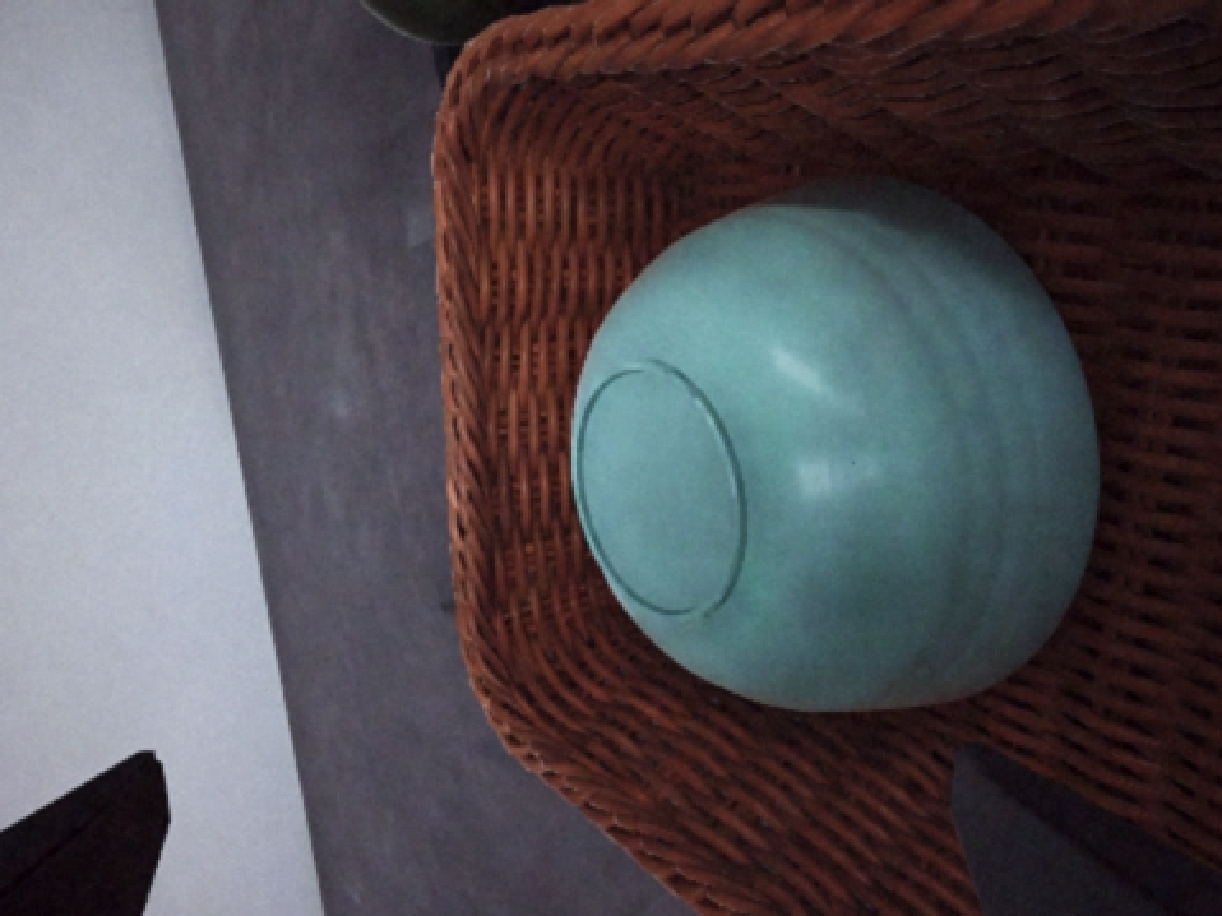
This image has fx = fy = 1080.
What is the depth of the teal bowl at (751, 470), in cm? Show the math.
Real size ≈ 10.5 cm
Opposite edges: (751, 204), (918, 706)
Apparent size = √((918 - 751)² + (706 - 204)²) = 529 px
Distance from the camera = focal length × real size / apparent size = 1080 × 10.5 / 529 = 21.4 cm
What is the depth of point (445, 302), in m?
0.292
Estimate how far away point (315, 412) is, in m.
0.574
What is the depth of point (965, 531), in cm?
19.0
